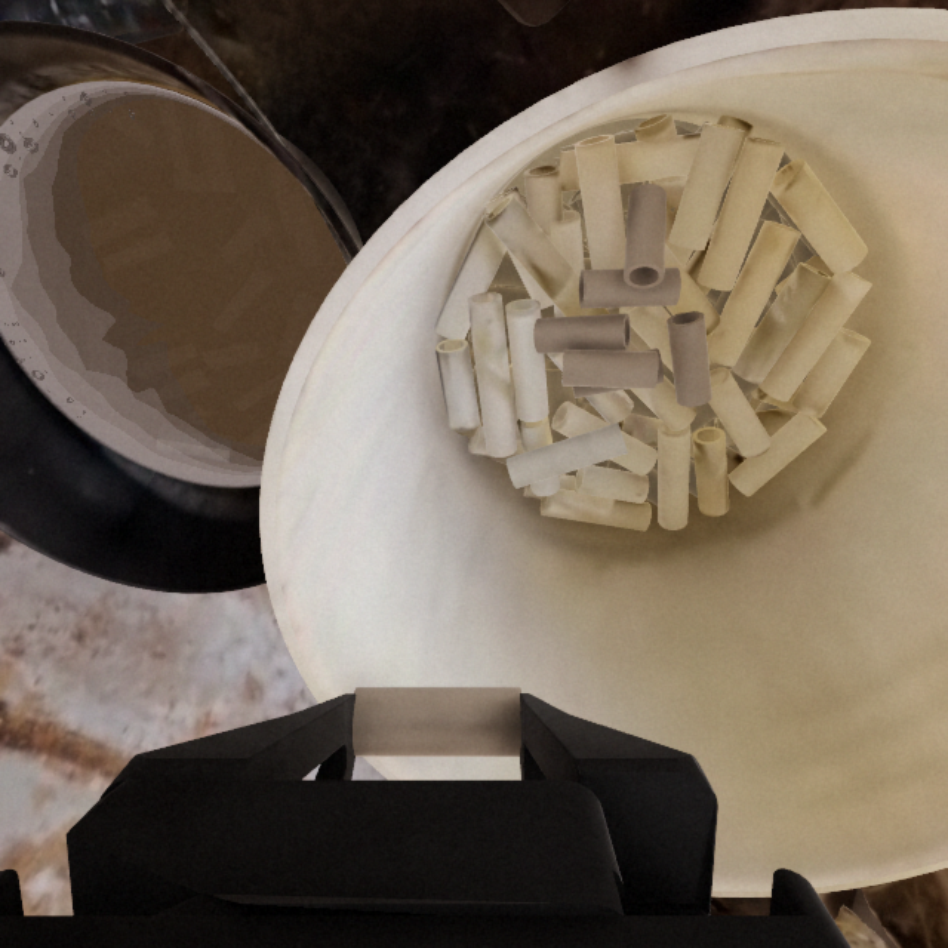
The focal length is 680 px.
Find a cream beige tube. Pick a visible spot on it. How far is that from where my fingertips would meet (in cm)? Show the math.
Where the fingertips would meet: at (438, 718), depth ≈ 17.4 cm
Cream beige tube: at (596, 197), depth ≈ 29.6 cm
Forward = object depth - fingertip depth = 29.6 - 17.4 = 12.2 cm
Right of the fingertips ≈ 6.3 cm
Down from the fingertips ≈ -18.4 cm
Total distance = sqrt(forward^2 + right^2 + down^2) = sqrt(12.2^2 + 6.3^2 + (-18.4)^2) = 23.0 cm
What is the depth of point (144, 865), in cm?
8.4
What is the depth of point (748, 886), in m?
0.234
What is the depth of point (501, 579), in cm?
34.0
